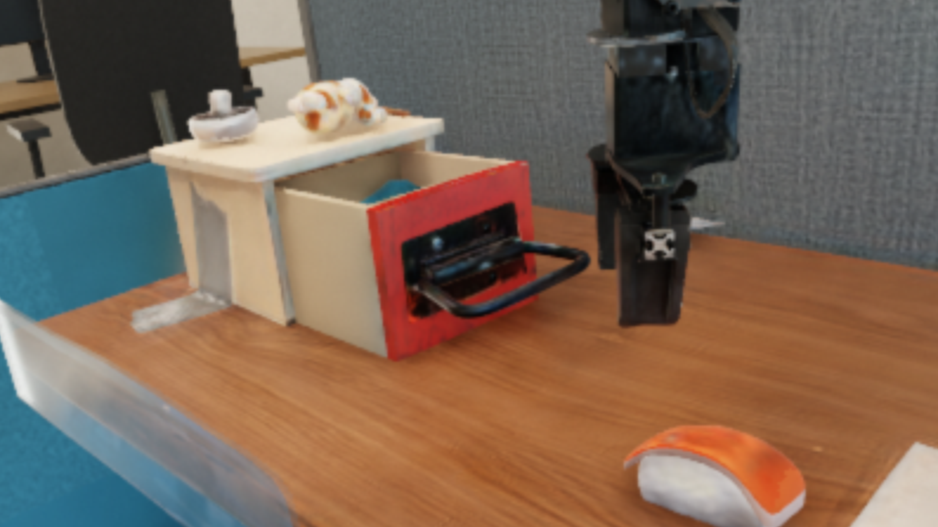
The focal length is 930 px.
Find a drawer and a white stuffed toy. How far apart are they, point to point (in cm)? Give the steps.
Drawer: pixel (473, 246), depth: about 53.1 cm
White stuffed toy: pixel (334, 116), depth: about 60.6 cm
Difference across the image: about 12.6 cm
Depth difference = 60.6 - 53.1 = 7.5 cm
Distance = sqrt(difference across the image^2 + depth difference^2) = sqrt(12.6^2 + 7.5^2) = 14.7 cm
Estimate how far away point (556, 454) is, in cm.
40.8
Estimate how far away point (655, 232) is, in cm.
33.6
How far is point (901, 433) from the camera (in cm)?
39.4
